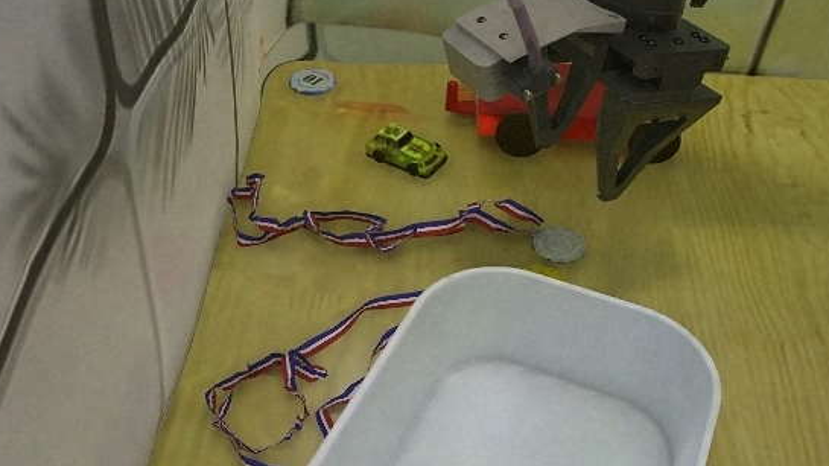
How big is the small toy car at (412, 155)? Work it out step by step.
True span: about 5.6 cm
Edges: (372, 136), (439, 168)
Span in the image = sqrt((439 - 372)^2 + (168 - 136)^2) = 74 px
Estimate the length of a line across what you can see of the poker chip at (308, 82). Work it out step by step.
True span: about 4.0 cm
Edges: (289, 82), (336, 82)
Span in the image = 336 - 289 = 47 px
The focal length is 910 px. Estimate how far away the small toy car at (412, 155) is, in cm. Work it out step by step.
Depth = focal length * true span / span in the image = 910 * 5.6 / 74 = 68.9 cm
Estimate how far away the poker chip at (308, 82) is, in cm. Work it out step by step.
Depth = focal length * true span / span in the image = 910 * 4.0 / 47 = 77.4 cm
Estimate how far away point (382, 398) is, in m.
0.458
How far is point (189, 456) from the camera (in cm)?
48.4
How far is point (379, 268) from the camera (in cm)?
60.1
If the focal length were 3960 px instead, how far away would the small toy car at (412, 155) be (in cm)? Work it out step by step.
Depth = focal length * true span / span in the image = 3960 * 5.6 / 74 = 299.7 cm
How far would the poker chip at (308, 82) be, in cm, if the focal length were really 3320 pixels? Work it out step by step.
Depth = focal length * true span / span in the image = 3320 * 4.0 / 47 = 282.6 cm
